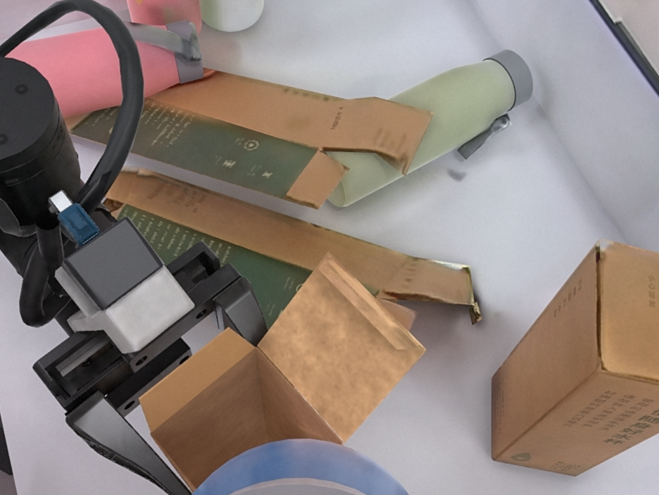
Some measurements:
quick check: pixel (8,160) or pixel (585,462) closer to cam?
pixel (8,160)
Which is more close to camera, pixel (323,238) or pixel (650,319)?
pixel (650,319)
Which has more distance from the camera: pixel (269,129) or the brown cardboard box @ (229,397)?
pixel (269,129)
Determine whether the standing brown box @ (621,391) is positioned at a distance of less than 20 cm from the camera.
nope
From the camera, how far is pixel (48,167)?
34.1 cm
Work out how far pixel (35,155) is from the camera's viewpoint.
32.7 cm
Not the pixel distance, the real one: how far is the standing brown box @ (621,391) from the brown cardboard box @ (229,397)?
19.1 cm
